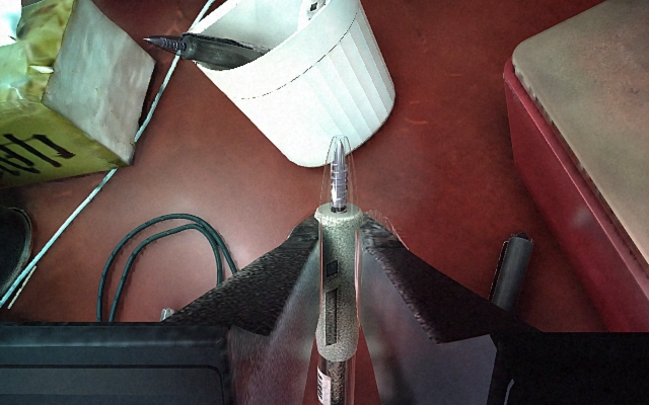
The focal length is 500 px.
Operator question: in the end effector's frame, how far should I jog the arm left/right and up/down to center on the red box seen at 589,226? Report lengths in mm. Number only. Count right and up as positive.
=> [+86, -20]
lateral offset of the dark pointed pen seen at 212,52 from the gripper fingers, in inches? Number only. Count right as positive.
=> -2
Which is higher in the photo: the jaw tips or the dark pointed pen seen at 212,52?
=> the dark pointed pen seen at 212,52
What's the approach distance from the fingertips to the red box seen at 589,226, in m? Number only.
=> 0.04
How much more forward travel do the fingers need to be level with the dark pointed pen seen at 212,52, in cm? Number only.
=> 13
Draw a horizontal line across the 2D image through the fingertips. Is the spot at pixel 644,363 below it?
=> yes
